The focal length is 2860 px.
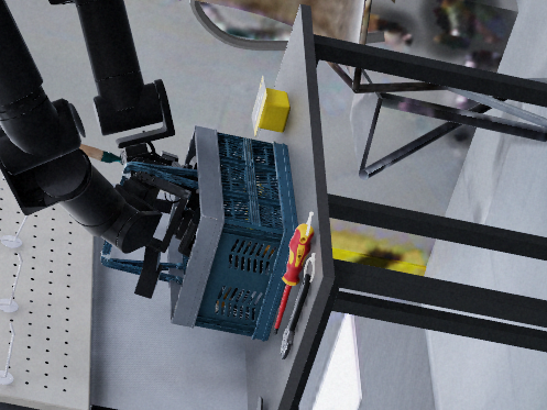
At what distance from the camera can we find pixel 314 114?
174.29 inches

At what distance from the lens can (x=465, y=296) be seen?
417.0cm

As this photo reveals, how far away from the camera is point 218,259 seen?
4322 millimetres

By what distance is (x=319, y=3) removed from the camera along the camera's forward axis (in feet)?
20.48

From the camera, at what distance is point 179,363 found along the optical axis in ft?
14.77

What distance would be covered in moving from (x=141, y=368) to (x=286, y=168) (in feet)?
1.27

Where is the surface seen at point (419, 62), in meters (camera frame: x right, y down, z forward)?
(0.240, -0.235, 4.689)

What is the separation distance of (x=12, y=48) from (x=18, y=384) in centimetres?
59.5

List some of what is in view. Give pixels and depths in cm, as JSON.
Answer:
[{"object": "blue grey crate", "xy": [208, 285], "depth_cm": 434.3}, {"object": "adjustable wrench", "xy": [299, 305], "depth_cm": 415.8}]

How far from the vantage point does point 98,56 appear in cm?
444.9

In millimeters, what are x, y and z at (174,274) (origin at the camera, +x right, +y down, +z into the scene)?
(-156, 109, 4491)

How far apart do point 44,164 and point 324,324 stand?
47.5cm

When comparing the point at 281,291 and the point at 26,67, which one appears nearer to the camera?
the point at 26,67

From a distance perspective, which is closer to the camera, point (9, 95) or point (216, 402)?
point (9, 95)

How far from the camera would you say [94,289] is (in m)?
4.60

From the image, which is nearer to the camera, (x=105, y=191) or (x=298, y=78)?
(x=105, y=191)

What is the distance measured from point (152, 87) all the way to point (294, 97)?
0.828 feet

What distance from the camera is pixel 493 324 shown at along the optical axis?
483.0cm
